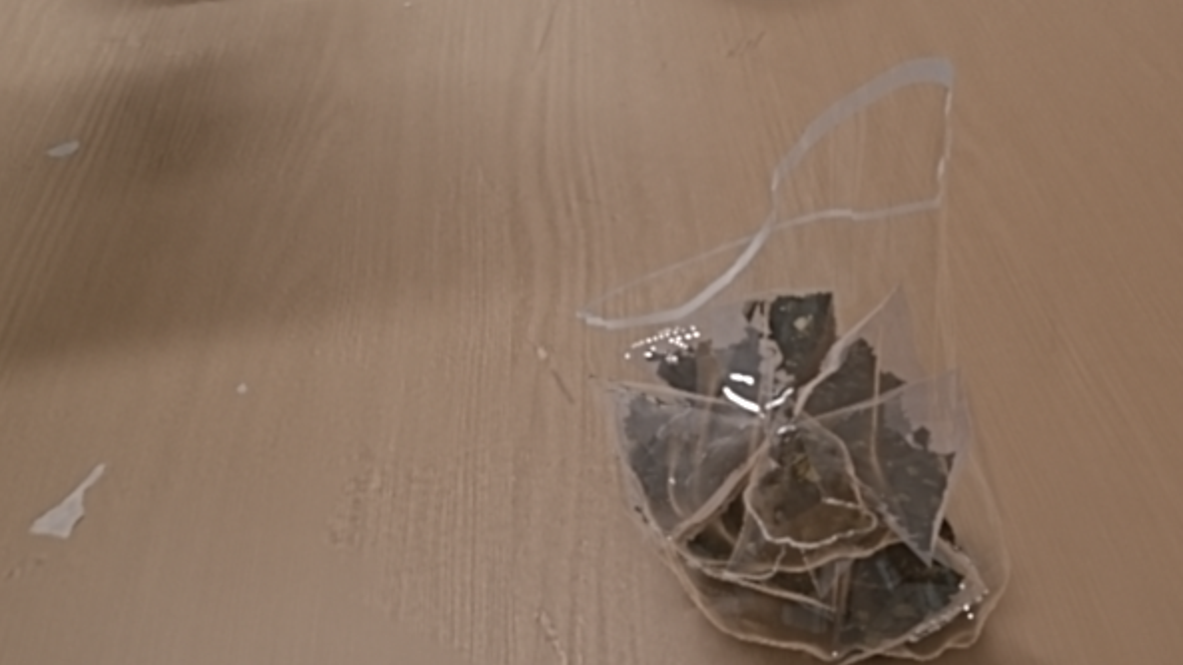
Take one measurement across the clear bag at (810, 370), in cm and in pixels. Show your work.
Physical span ≈ 9.4 cm
Opposite edges: (602, 395), (955, 354)
Span in the image = √((955 - 602)² + (395 - 354)²) = 355 px
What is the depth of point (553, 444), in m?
0.422
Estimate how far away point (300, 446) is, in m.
0.433
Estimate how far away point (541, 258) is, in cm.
49.6
